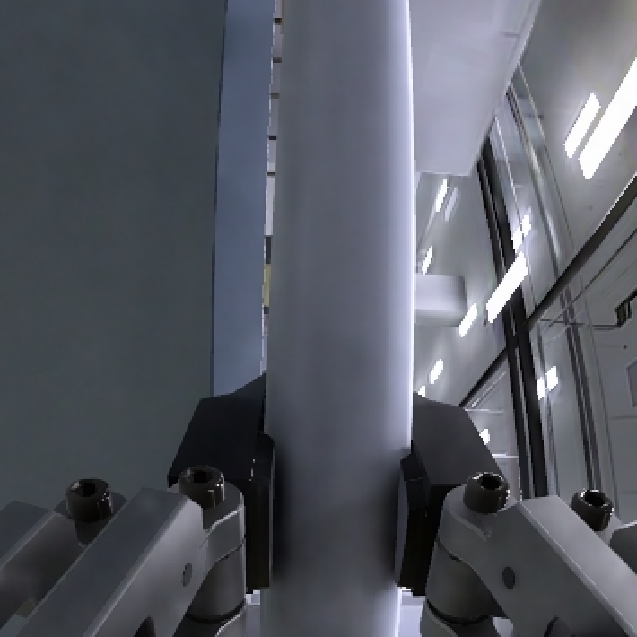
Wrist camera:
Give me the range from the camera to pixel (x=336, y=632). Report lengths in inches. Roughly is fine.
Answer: 3 in or so.
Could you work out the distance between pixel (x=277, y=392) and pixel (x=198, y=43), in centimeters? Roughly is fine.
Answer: Straight line: 15 cm.
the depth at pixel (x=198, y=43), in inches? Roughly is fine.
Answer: Estimated at 7 in.
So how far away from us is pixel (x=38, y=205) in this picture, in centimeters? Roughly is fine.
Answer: 19 cm.
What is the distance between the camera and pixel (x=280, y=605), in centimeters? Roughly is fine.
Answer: It's about 8 cm away.
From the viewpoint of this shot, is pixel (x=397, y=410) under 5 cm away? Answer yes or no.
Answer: no
